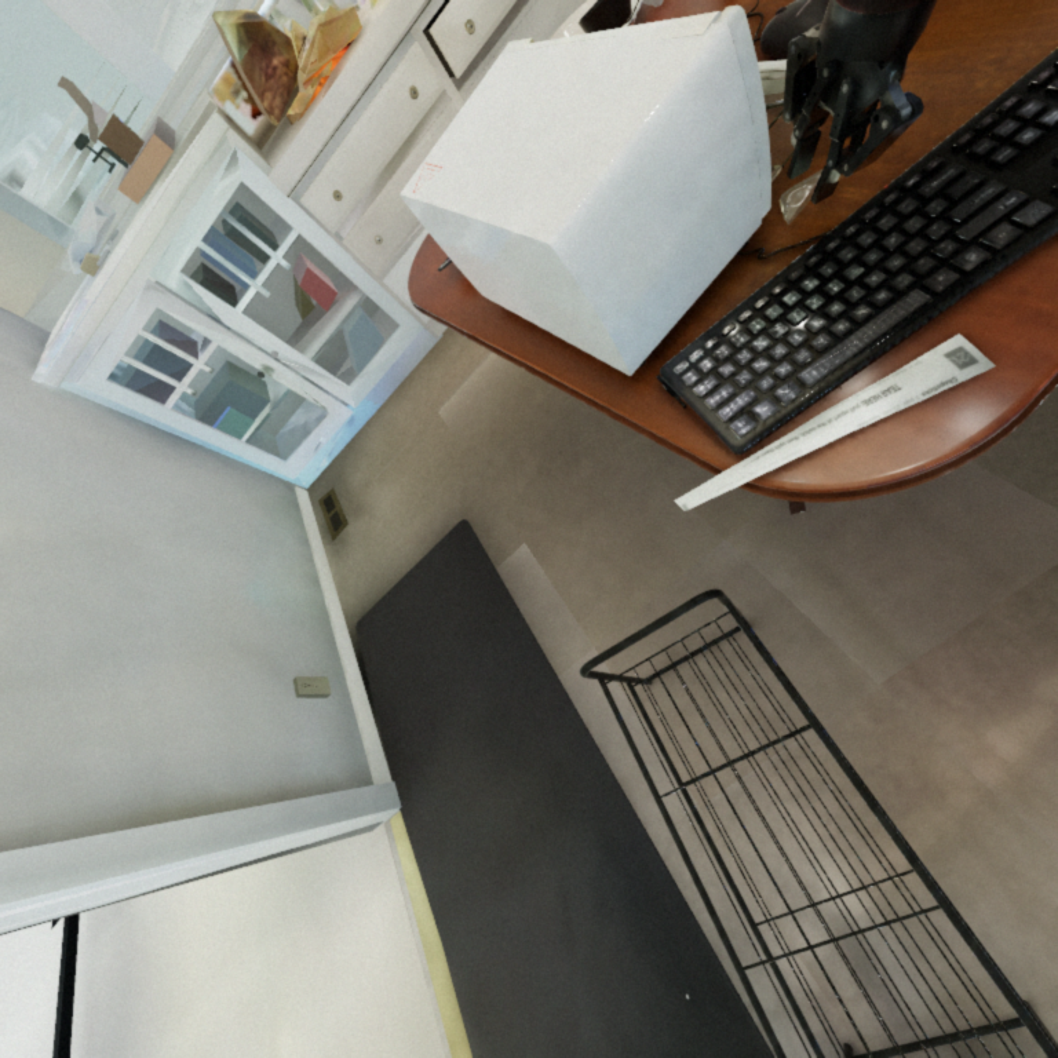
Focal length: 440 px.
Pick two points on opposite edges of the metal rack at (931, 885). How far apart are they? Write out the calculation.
Real size ~ 30.7 cm
Edges: (719, 935), (885, 812)
Size in the image = sqrt((885 - 719)**2 + (935 - 812)**2) = 207 px
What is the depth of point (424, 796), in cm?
140.0
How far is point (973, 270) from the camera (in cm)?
36.1
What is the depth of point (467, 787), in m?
1.33
